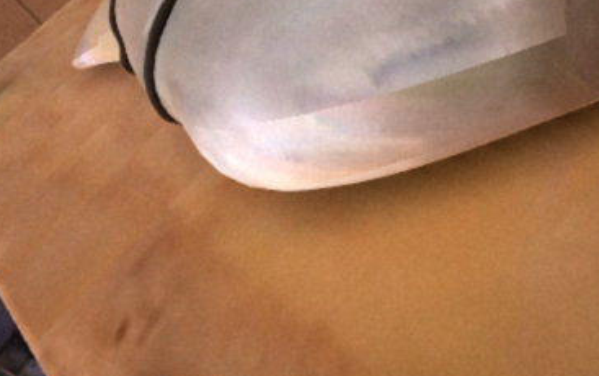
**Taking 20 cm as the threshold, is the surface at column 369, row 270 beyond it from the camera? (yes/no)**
No.

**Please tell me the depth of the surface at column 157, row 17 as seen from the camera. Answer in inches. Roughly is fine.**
7 in.

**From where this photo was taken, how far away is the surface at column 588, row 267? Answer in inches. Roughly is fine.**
Approximately 4 in.

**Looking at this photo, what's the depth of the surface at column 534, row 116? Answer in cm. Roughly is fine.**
Maybe 11 cm.

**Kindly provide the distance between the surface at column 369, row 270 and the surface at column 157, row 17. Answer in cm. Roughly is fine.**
About 8 cm.

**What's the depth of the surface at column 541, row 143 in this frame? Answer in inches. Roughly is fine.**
Close to 5 in.

